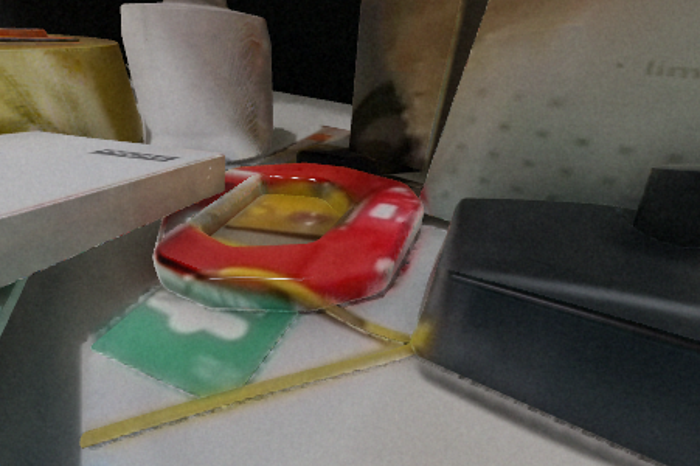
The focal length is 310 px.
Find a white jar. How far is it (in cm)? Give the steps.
Pixel: (216, 92)
Opposite edges: (132, 75), (271, 70)
Apparent size = sqrt((271 - 132)**2 + (75 - 70)**2) = 139 px
Physical size ~ 5.4 cm
Depth = focal length * physical size / apparent size = 310 * 5.4 / 139 = 12.0 cm
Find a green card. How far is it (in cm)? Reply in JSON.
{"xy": [162, 323], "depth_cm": 6.4}
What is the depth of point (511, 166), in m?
0.086
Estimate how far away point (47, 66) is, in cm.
10.9
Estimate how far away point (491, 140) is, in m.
0.087
